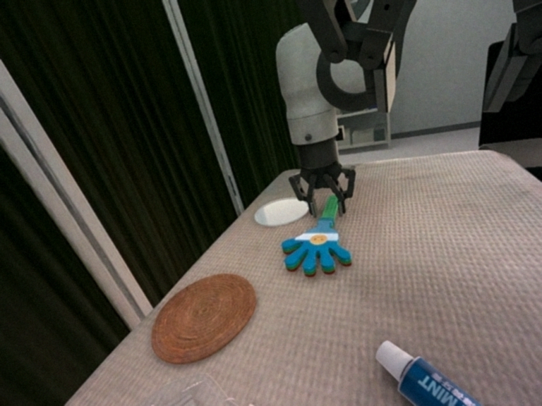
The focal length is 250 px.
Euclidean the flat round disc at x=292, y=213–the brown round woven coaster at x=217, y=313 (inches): 12.2
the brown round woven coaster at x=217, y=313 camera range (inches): 14.7
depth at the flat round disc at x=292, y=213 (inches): 24.1
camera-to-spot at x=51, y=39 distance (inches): 16.8
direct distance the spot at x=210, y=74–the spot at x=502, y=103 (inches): 32.1
